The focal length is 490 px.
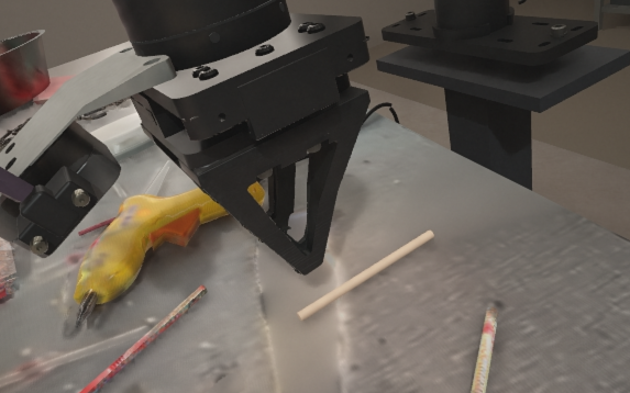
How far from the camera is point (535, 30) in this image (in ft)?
1.297

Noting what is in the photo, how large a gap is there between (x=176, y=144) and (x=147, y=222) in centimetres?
18.8

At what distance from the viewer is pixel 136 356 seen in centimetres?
25.6

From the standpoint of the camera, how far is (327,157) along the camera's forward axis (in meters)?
0.187

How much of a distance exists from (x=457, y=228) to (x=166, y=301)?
0.577 feet

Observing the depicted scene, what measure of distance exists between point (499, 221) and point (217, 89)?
0.201 meters

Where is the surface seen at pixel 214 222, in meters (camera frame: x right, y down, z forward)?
(-0.072, 0.019, 0.352)

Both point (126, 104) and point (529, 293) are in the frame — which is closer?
point (529, 293)

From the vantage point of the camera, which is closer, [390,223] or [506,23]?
[390,223]

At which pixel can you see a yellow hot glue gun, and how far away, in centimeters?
[147, 231], 32.8 centimeters

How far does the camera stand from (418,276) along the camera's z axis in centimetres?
25.7

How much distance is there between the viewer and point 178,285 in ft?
0.979

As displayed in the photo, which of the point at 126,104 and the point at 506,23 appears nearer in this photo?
the point at 506,23

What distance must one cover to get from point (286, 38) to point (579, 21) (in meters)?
0.331

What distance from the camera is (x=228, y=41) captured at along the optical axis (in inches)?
6.01

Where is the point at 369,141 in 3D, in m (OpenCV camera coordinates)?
(0.045, -0.046, 0.402)

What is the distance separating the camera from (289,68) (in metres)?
0.141

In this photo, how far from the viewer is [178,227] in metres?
0.323

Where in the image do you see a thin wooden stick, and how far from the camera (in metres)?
(372, 270), 0.262 metres
